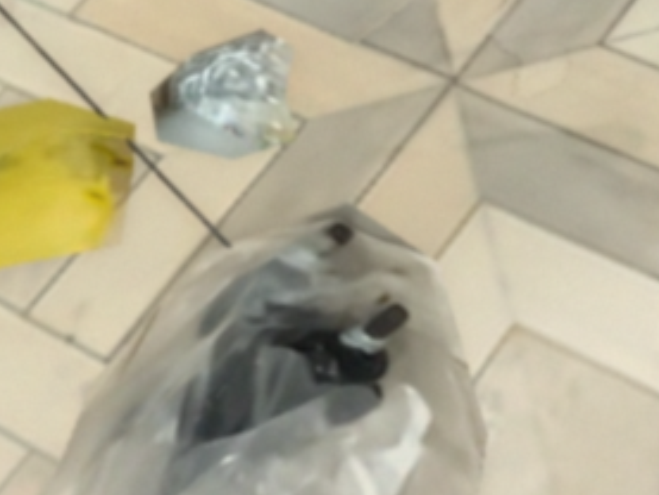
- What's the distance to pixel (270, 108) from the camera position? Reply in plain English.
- It's 115.8 cm away.
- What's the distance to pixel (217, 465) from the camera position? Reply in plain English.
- It's 99.2 cm away.
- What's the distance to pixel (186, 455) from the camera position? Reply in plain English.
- It's 100.4 cm away.
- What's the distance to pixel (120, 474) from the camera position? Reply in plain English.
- It's 101.8 cm away.
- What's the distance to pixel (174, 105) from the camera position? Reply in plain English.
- It's 117.1 cm away.
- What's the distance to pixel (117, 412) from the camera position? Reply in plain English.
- It's 105.9 cm away.
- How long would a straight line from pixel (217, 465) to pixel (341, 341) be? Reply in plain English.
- I get 8.8 cm.
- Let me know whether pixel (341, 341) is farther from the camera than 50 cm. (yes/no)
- yes
